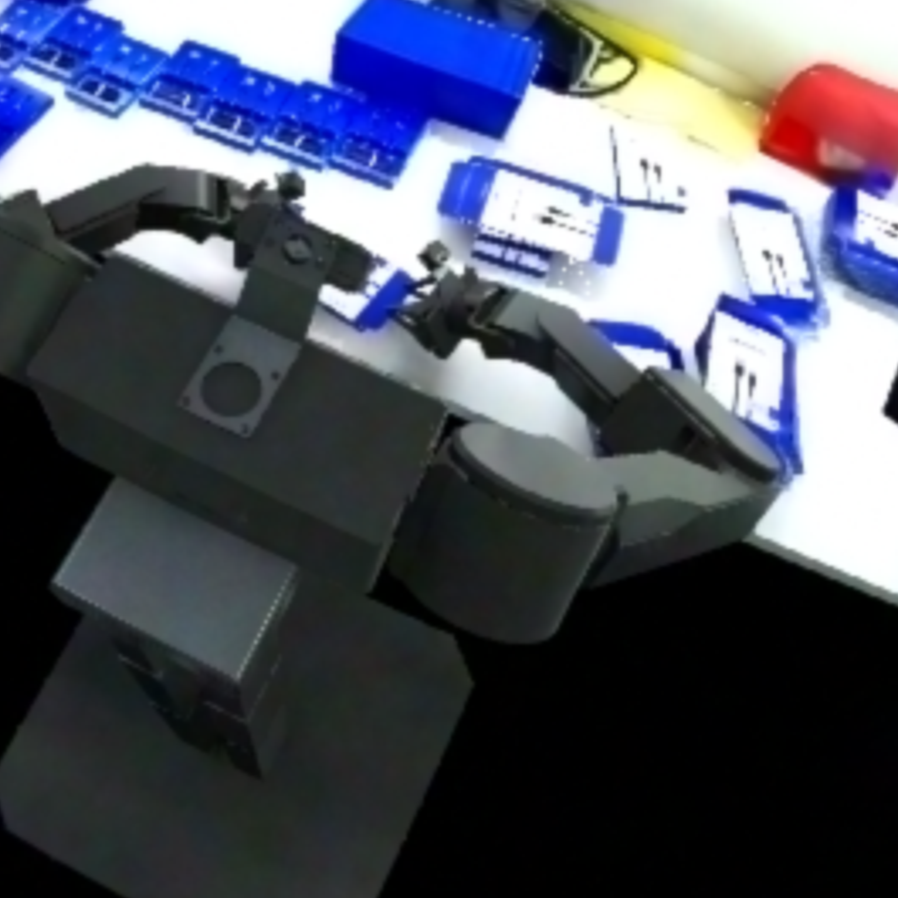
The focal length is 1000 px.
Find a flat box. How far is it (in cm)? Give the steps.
Pixel: (570, 215)
Endpoints: (466, 183), (623, 235)
Size in pixels = sqrt((623 - 466)^2 + (235 - 183)^2) = 165 px
Real size ≈ 22.4 cm
Depth = focal length * real size / size in pixels = 1000 * 22.4 / 165 = 135.8 cm
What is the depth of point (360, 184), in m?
1.385
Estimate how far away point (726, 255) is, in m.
1.391
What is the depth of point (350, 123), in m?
1.423
